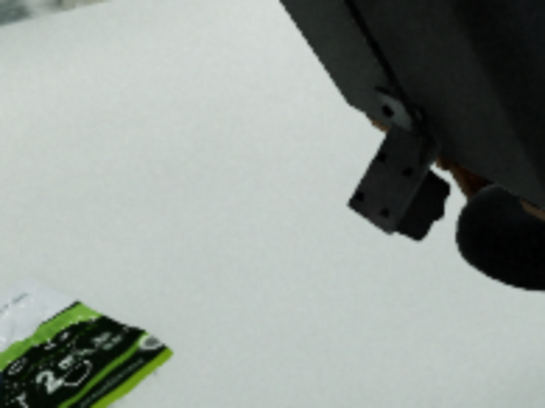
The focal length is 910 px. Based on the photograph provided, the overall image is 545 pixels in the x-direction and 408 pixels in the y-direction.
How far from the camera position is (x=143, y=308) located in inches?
23.38

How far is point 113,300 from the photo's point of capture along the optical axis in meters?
0.610

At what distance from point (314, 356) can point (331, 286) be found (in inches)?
2.49

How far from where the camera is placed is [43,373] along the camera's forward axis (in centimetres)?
54.7

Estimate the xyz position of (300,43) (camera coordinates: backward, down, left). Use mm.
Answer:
(-923, -164, -28)

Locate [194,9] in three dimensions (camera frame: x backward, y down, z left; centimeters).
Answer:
(-109.6, -23.6, 9.5)

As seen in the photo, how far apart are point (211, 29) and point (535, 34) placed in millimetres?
819

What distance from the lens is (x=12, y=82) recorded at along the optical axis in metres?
1.028

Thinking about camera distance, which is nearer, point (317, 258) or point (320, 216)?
point (317, 258)

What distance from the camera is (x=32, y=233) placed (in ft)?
2.349

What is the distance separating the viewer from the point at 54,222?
723 mm

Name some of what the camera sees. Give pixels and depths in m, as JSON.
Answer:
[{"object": "face mask packet", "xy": [4, 406], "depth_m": 0.529}]

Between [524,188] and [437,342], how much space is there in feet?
0.776

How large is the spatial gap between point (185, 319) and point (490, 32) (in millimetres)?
381

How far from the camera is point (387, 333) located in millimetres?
518

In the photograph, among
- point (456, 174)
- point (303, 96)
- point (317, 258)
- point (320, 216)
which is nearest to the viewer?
point (456, 174)

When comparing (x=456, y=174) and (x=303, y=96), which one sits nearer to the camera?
(x=456, y=174)

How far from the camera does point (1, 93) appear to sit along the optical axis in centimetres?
100.5
